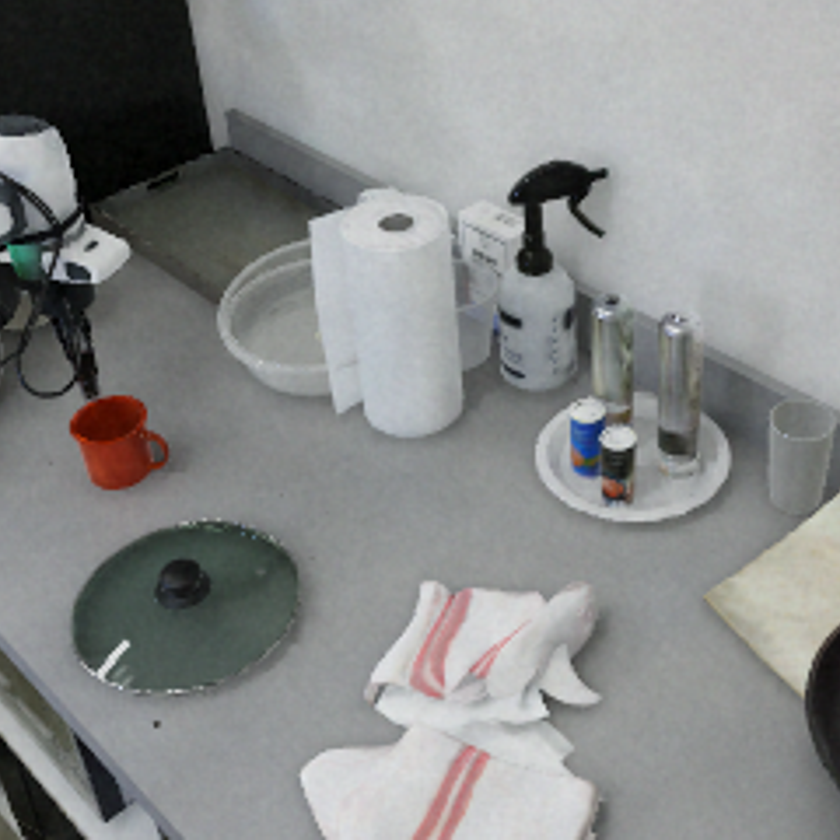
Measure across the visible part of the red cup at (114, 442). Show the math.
Physical size ≈ 8.1 cm
Endpoints: (84, 458), (146, 427)
Size in the image = √((146 − 84)² + (458 − 427)²) = 69 px
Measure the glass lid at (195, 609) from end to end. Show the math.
Physical size ≈ 24.7 cm
Endpoints: (70, 609), (297, 609)
Size in the image = 297 − 70 = 227 px
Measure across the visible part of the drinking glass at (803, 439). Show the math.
Physical size ≈ 13.0 cm
Endpoints: (803, 399), (803, 514)
Size in the image = 514 − 399 = 115 px
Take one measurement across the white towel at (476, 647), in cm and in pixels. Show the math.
Physical size ≈ 18.9 cm
Endpoints: (410, 624), (583, 684)
Size in the image = √((583 − 410)² + (684 − 624)²) = 183 px
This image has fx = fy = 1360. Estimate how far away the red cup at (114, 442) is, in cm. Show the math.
Distance from the camera = focal length × physical size / size in the image = 1360 × 8.1 / 69 = 159.7 cm
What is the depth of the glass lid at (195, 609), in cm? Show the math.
Distance from the camera = focal length × physical size / size in the image = 1360 × 24.7 / 227 = 148.0 cm
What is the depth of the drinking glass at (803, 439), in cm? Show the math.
Distance from the camera = focal length × physical size / size in the image = 1360 × 13.0 / 115 = 153.7 cm
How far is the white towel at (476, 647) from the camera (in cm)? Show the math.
Distance from the camera = focal length × physical size / size in the image = 1360 × 18.9 / 183 = 140.5 cm
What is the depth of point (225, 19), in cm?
216.7
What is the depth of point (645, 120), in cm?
157.2
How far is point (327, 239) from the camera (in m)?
1.627
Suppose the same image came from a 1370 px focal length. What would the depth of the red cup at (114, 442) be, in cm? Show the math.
Distance from the camera = focal length × physical size / size in the image = 1370 × 8.1 / 69 = 160.8 cm
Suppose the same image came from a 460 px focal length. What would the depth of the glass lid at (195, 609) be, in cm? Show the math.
Distance from the camera = focal length × physical size / size in the image = 460 × 24.7 / 227 = 50.1 cm
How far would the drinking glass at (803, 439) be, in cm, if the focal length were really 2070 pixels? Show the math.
Distance from the camera = focal length × physical size / size in the image = 2070 × 13.0 / 115 = 234.0 cm
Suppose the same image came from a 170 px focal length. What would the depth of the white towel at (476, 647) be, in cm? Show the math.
Distance from the camera = focal length × physical size / size in the image = 170 × 18.9 / 183 = 17.6 cm
